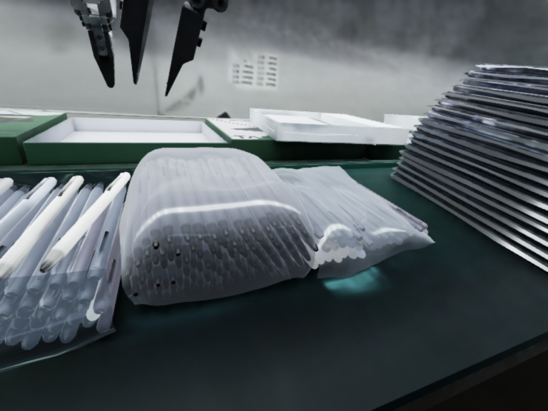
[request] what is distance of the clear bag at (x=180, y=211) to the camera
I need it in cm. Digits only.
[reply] 17.2
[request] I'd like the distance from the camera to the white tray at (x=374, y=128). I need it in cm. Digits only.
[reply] 49.6
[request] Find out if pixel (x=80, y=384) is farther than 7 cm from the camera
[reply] yes
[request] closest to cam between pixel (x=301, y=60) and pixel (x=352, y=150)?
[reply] pixel (x=352, y=150)
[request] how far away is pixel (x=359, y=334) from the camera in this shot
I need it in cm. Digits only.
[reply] 18.6
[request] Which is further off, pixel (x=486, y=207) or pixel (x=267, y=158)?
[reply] pixel (x=267, y=158)
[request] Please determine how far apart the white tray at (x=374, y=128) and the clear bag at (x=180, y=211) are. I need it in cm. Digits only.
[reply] 42.6
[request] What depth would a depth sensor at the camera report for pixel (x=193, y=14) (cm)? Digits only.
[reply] 16.4
